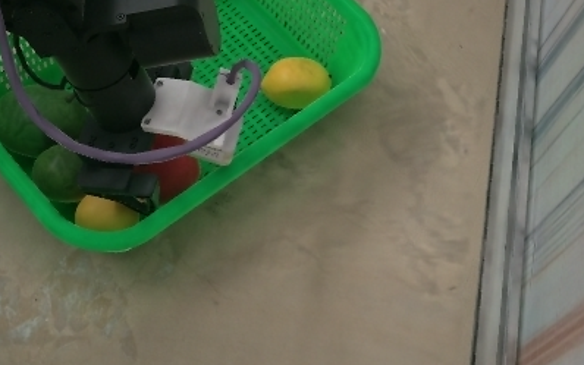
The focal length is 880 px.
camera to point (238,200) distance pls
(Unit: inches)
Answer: 34.2 inches
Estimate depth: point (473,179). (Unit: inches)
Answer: 36.2 inches
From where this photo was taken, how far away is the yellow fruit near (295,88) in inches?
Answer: 34.7 inches
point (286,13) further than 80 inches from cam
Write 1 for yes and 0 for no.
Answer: 0
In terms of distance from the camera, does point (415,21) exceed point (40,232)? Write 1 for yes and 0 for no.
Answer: 1
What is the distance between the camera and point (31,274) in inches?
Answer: 31.5 inches
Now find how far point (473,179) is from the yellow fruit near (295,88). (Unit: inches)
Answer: 8.2 inches
